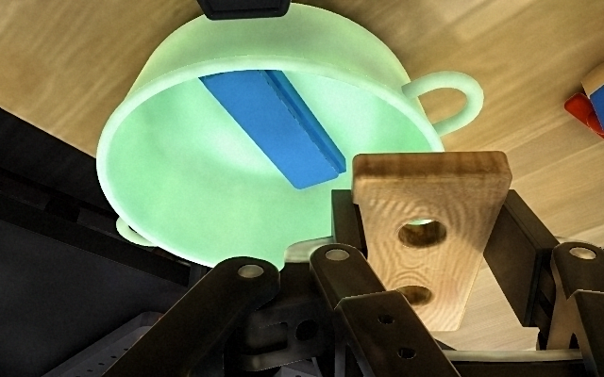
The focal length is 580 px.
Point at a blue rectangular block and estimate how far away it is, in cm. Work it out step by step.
Location: (268, 107)
Opposite edges: (253, 141), (301, 98)
Size in the image = √((301 − 253)² + (141 − 98)²) = 64 px
True size ≈ 3.2 cm
Depth = focal length × true size ÷ size in the image = 580 × 3.2 ÷ 64 = 29.0 cm
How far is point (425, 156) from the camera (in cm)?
15.0
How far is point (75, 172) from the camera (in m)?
1.559
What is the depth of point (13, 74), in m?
0.280
